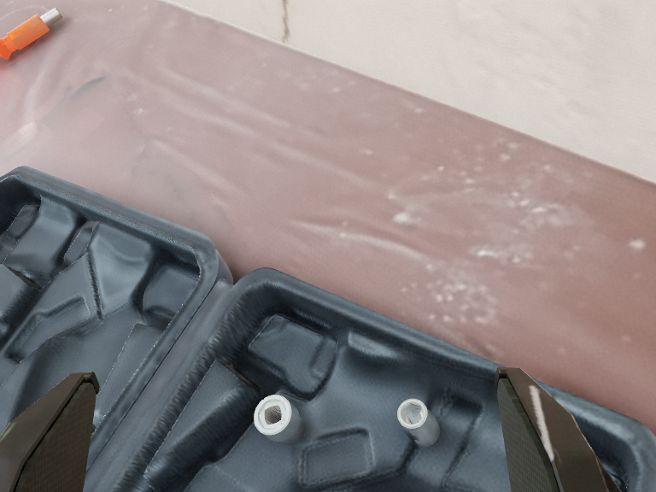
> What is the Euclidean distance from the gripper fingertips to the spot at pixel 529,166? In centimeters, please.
It measures 21.1 cm.
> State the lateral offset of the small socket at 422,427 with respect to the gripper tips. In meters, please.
Just about 0.040 m right.
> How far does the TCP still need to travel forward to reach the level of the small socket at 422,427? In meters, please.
Roughly 0.051 m.
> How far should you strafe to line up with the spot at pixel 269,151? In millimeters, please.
Roughly 28 mm left.
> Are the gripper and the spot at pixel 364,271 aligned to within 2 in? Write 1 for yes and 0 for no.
0
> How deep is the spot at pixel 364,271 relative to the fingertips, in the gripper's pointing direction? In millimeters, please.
Roughly 140 mm ahead of the tips.
